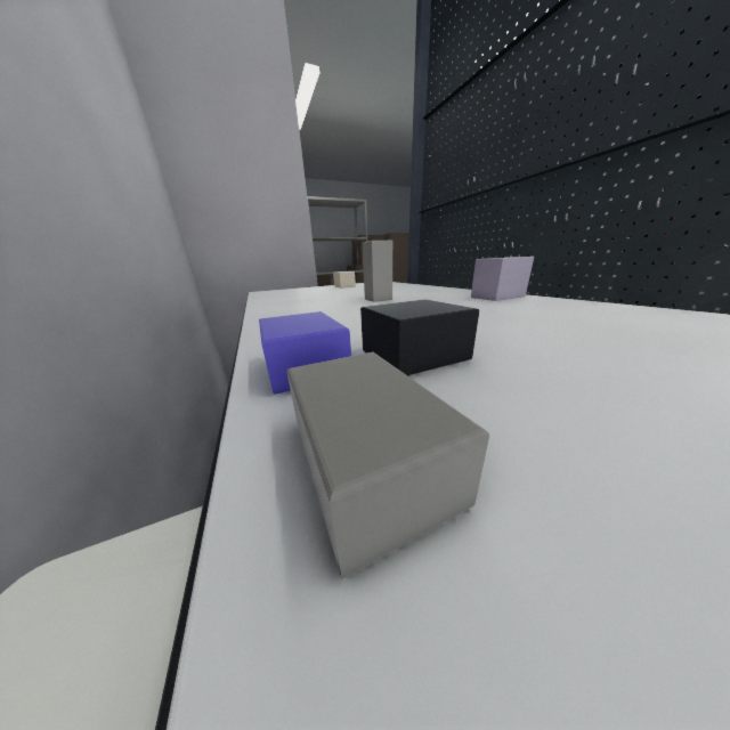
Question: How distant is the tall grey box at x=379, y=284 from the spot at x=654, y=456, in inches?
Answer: 19 inches.

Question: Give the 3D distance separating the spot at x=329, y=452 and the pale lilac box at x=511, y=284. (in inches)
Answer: 21 inches.

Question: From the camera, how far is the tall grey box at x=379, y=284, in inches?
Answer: 21 inches.

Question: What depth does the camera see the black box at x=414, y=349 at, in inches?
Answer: 7 inches.

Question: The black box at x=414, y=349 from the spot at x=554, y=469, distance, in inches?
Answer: 4 inches.

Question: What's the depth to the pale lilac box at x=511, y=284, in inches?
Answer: 19 inches.

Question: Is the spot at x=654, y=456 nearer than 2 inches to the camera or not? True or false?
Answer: False.

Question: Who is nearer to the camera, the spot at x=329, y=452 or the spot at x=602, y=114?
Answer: The spot at x=329, y=452.

